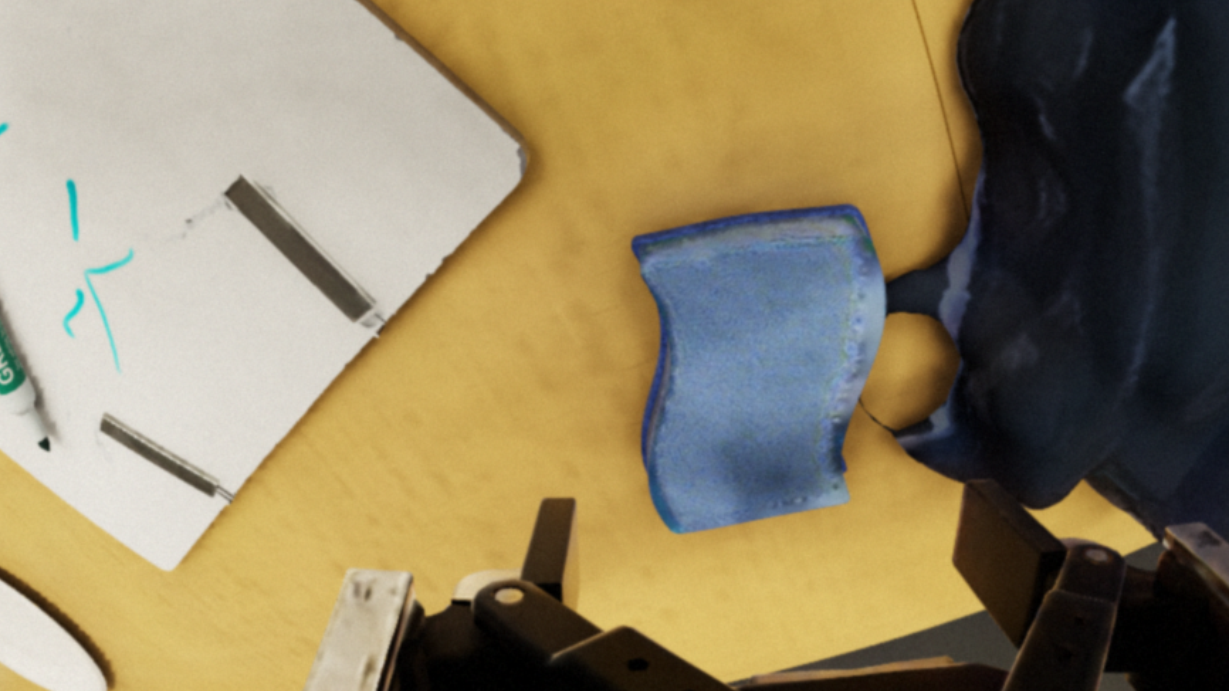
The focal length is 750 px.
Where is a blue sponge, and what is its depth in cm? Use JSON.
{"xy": [789, 393], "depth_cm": 22.6}
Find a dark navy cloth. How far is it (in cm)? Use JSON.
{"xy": [1228, 139], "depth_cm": 12.6}
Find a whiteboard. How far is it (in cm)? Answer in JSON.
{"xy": [159, 264], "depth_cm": 22.1}
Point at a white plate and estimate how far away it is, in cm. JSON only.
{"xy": [60, 659], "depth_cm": 41.5}
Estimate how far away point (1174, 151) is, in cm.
13.6
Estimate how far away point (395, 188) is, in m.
0.206
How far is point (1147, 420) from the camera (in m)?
0.192
